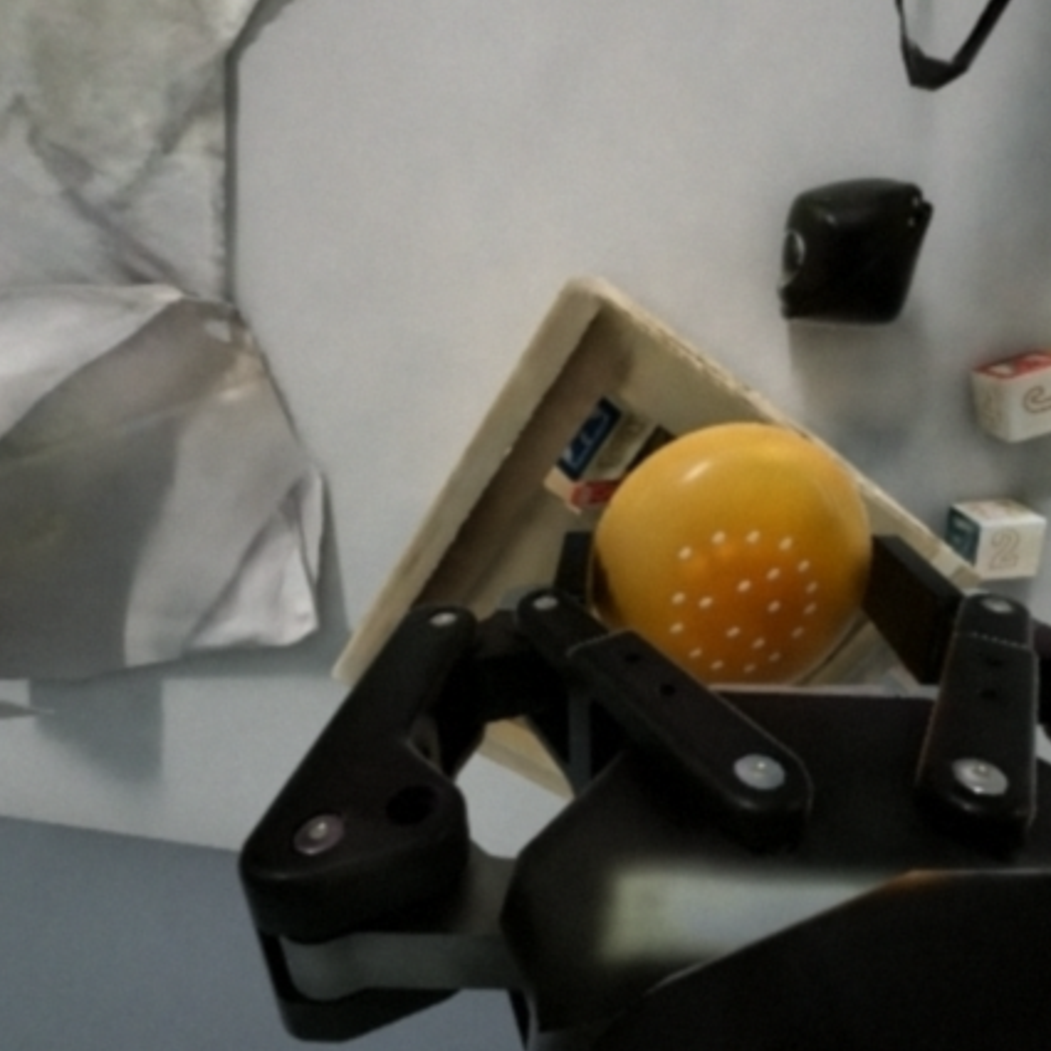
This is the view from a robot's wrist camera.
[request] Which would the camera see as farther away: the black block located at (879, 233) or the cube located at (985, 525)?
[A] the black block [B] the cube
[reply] B
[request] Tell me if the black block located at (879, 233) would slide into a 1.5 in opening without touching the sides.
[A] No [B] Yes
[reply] A
